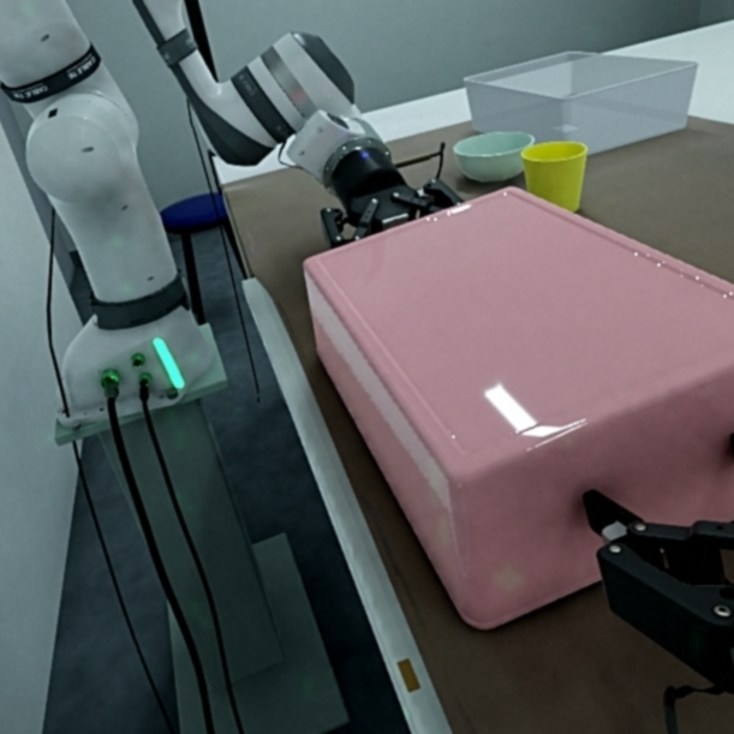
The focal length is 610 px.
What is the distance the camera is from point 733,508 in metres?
0.387

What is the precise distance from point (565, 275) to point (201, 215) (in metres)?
1.690

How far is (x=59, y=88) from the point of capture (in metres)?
0.624

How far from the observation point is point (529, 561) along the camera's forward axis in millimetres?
353

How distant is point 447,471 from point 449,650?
0.106 metres

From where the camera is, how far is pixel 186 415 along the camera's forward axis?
83.4 centimetres

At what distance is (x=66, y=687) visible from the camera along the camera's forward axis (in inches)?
46.68

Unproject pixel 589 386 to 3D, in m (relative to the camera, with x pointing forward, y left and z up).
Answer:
(0.348, -0.117, -0.007)

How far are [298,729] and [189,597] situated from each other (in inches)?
11.07

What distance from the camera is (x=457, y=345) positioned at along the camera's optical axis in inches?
15.70

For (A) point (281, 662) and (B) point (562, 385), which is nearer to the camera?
(B) point (562, 385)

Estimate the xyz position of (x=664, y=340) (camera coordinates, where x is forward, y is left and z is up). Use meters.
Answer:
(0.365, -0.165, 0.018)

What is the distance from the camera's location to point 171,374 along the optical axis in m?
0.776

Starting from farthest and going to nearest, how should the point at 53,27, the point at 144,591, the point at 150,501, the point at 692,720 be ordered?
1. the point at 144,591
2. the point at 150,501
3. the point at 53,27
4. the point at 692,720

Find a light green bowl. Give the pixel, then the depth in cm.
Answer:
(494, 161), 87.9 cm

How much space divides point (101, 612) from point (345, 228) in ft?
3.231

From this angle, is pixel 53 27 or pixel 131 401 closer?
pixel 53 27

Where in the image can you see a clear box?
[643, 95]

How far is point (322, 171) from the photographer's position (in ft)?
2.216
